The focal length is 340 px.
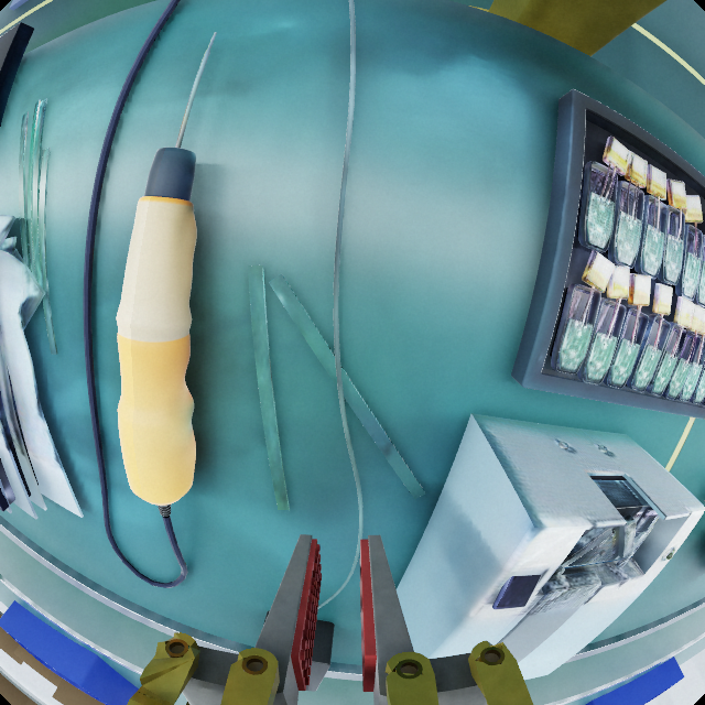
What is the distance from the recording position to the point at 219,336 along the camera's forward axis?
0.570ft

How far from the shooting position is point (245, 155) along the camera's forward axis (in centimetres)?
14.6

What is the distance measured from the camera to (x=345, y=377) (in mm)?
174

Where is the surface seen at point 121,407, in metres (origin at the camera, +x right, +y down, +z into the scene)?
(-0.121, 0.029, 0.147)

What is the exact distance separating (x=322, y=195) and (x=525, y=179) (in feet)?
0.344

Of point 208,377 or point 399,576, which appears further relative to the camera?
point 399,576

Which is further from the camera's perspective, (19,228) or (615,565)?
(19,228)

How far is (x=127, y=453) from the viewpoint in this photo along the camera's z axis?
15.1cm

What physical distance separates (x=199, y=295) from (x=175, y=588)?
304mm

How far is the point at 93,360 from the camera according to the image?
0.596 ft

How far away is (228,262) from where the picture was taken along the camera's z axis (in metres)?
0.162

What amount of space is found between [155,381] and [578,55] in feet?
1.007

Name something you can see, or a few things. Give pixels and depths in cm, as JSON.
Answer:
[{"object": "green circuit board", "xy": [649, 259], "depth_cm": 13.0}, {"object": "green strip", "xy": [268, 403], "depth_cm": 18.1}, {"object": "dark cable", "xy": [112, 129], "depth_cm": 13.5}]

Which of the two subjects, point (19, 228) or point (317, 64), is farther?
point (19, 228)

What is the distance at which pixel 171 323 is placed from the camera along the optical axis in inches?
5.55

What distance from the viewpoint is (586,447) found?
0.154m

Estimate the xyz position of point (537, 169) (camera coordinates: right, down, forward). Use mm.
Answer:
(96, -95, 139)

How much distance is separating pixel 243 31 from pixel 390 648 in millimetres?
271
